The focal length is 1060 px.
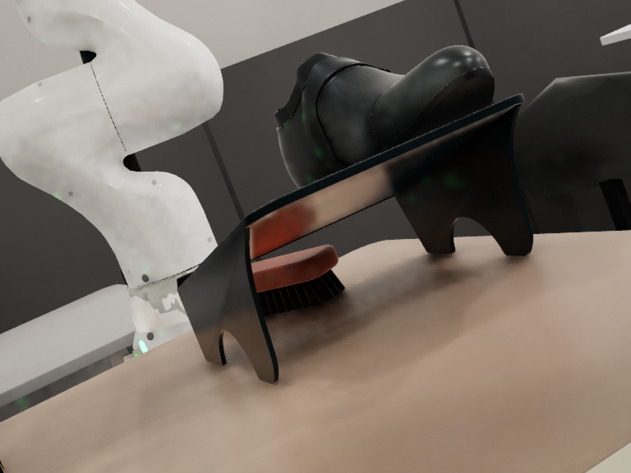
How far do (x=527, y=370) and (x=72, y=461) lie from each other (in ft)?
1.06

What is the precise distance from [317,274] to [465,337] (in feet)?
0.80

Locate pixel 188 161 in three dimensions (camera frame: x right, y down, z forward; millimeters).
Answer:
(-296, -175, 2481)

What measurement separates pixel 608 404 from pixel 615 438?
0.04 meters

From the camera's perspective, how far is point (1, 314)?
2281 mm

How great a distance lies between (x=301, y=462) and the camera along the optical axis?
1.810 ft

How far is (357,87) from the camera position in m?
0.74

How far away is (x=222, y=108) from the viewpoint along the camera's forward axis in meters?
2.52

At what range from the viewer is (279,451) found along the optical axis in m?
0.58

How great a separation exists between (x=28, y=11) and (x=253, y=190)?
1.42m

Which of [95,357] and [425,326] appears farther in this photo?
[95,357]

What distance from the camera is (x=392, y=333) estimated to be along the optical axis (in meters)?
0.72

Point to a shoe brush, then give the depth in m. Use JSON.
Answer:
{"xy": [309, 282], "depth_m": 0.893}

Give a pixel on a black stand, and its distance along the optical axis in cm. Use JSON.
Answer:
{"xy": [467, 180], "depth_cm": 81.2}

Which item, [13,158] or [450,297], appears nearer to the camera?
[450,297]

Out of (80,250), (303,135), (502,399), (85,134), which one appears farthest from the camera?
(80,250)

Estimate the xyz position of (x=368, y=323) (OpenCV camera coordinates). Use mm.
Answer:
(38, 63, 772)

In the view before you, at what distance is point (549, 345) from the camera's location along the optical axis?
584mm

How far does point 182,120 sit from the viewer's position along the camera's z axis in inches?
45.54
